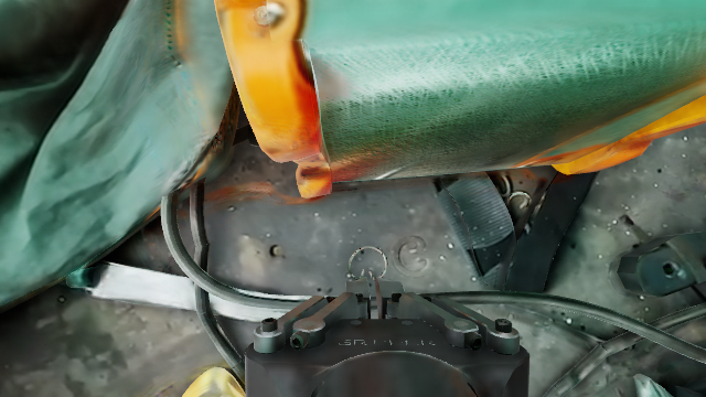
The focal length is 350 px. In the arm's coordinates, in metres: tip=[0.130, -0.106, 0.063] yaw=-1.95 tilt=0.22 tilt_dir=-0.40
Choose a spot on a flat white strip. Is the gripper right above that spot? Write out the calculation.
Flat white strip: at (153, 287)
Spot straight below the gripper: (367, 275)
Error right in the image ≈ -0.175 m
Error up in the image ≈ -0.009 m
Image right, in the arm's axes = (cos(yaw), sin(yaw)) = (cos(-1.95), sin(-1.95)) = (-0.370, -0.929)
Image up, in the arm's axes = (-sin(yaw), cos(yaw)) = (0.929, -0.370)
Move = error right · image right + error up · image up = -0.175 · (-0.370, -0.929) + (-0.009) · (0.929, -0.370) = (0.056, 0.166) m
New position = tip + move = (0.130, -0.106) + (0.056, 0.166) = (0.186, 0.060) m
Distance to move = √(0.056² + 0.166²) = 0.175 m
Lined up (within 0.02 m)? 0.175 ≥ 0.02, so no
